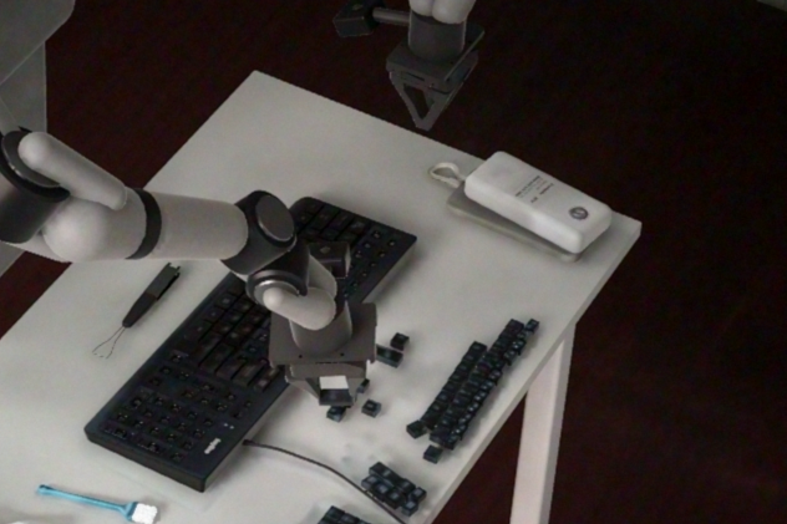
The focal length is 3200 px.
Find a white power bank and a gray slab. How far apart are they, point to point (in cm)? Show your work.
White power bank: pixel (523, 182), depth ≈ 338.6 cm
Gray slab: pixel (477, 212), depth ≈ 339.3 cm
Offset in the image plane ≈ 5.8 cm
Depth offset = 339.3 - 338.6 = 0.7 cm
Distance = √(offset in the image plane² + depth offset²) = √(5.8² + 0.7²) = 5.8 cm
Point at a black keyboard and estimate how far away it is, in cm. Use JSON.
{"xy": [179, 427], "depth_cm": 313.6}
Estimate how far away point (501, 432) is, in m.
4.21
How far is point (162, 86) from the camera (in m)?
4.70
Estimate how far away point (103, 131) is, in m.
4.62
